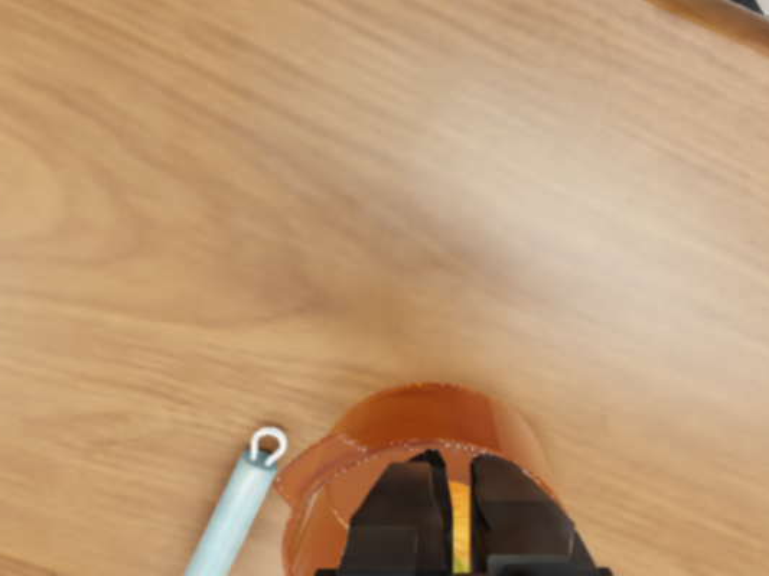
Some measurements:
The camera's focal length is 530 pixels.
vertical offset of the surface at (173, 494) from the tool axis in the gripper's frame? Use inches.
down 1.2 in
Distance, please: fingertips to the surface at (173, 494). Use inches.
5.1 in
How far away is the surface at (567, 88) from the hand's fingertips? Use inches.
4.4 in
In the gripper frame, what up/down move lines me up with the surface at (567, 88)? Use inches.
up 4.0 in
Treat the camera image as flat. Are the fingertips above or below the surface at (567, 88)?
below
